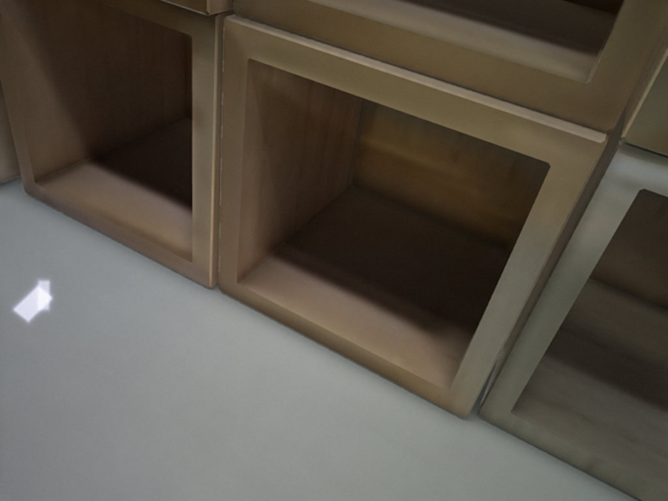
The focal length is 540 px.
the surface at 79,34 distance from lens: 18.7 cm
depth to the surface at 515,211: 20.1 cm
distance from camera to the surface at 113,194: 19.8 cm
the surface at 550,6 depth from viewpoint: 15.3 cm
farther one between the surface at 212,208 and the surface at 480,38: The surface at 212,208
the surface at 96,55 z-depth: 19.7 cm
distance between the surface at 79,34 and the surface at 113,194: 5.6 cm
